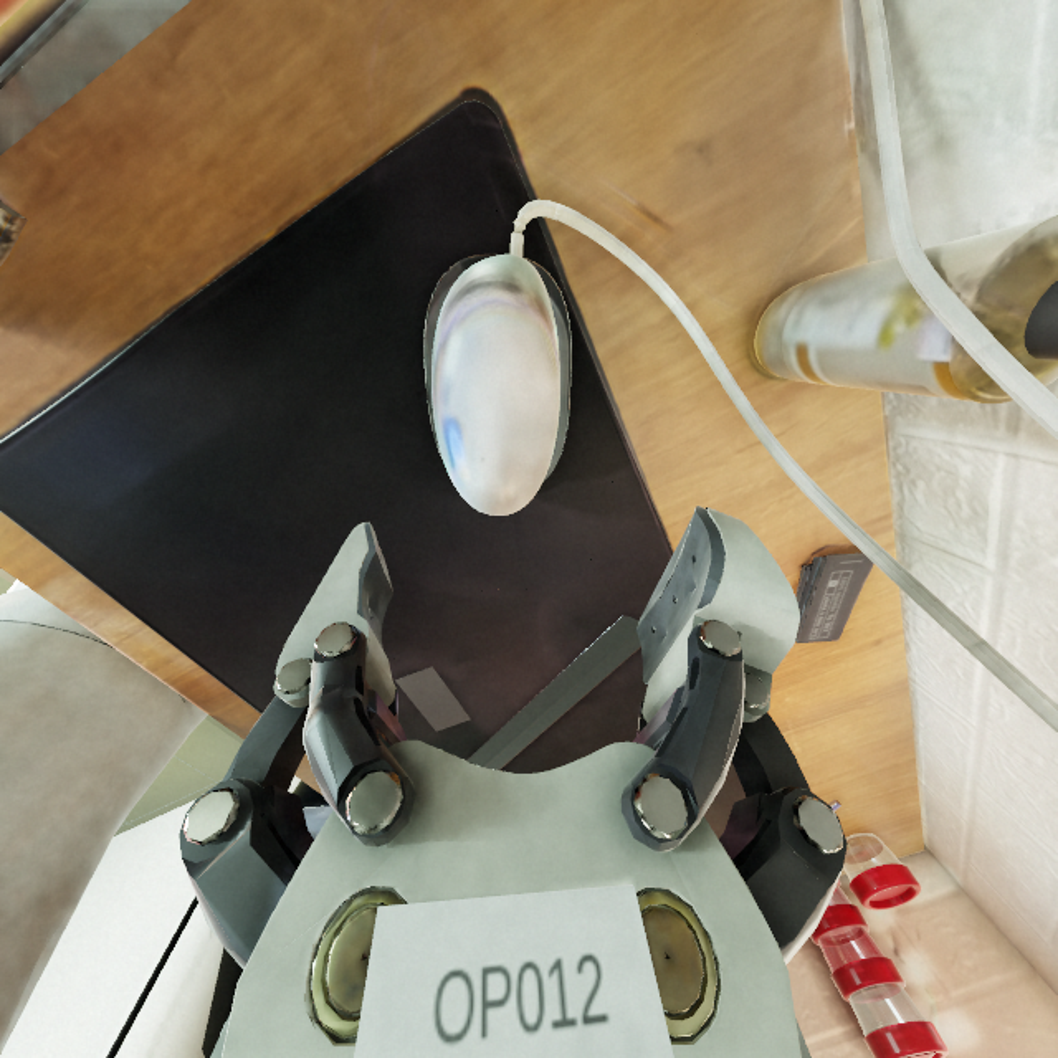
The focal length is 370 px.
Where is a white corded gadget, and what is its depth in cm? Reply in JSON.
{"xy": [485, 369], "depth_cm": 12.4}
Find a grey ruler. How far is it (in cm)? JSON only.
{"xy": [571, 685], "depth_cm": 35.0}
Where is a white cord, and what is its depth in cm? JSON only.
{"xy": [1019, 683], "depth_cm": 11.1}
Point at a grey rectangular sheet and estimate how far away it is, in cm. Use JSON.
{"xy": [440, 716], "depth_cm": 36.0}
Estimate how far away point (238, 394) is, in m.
0.229
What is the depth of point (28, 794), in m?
0.268
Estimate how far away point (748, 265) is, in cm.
21.8
